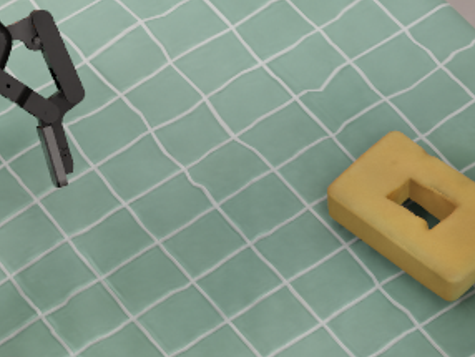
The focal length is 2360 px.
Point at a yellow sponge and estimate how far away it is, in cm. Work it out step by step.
Pixel: (381, 216)
Edges: (389, 260), (456, 169)
Size in pixels = √((456 - 389)² + (260 - 169)²) = 113 px
Physical size ≈ 7.3 cm
Depth = focal length · physical size / size in pixels = 2360 · 7.3 / 113 = 152.5 cm
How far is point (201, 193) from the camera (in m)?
1.549
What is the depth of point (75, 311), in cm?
150.4
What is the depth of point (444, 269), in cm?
146.1
